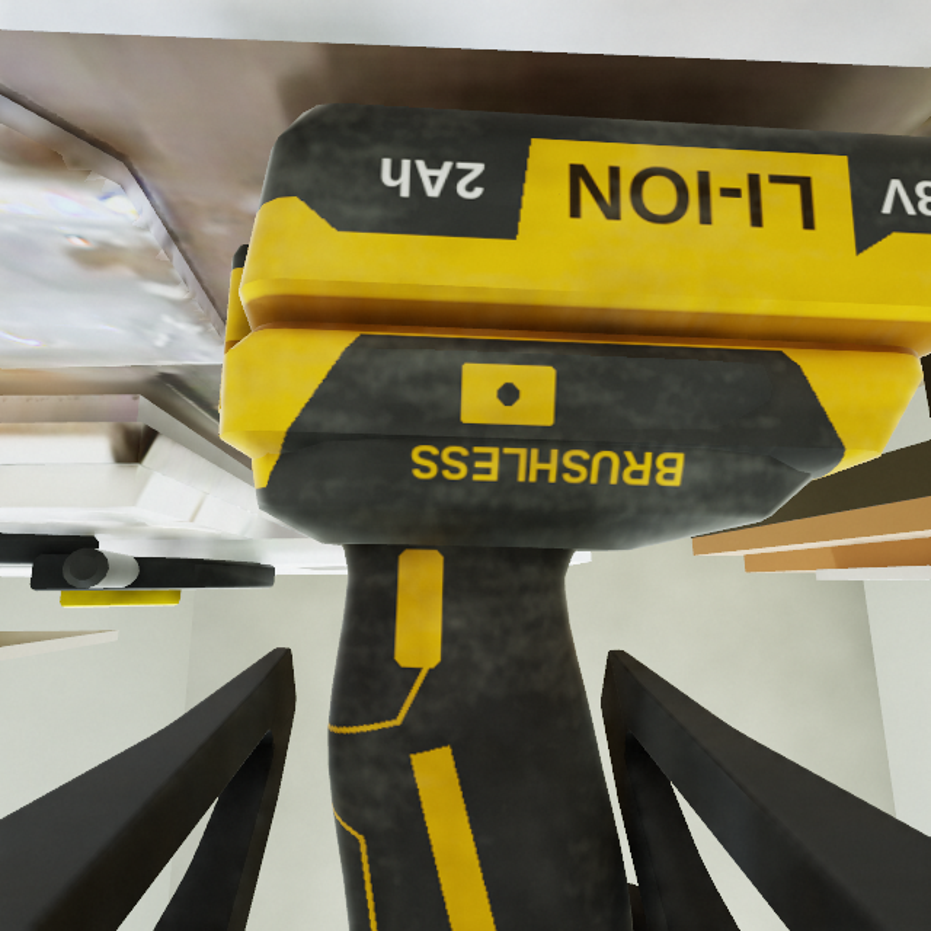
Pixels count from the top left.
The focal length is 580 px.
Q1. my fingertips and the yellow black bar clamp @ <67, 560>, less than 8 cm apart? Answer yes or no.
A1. no

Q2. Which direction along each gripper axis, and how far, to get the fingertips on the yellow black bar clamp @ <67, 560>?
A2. left: 14.8 cm / down: 3.9 cm / forward: 10.9 cm

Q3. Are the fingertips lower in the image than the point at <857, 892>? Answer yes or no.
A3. no

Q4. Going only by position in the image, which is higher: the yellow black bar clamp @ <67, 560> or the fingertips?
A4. the yellow black bar clamp @ <67, 560>

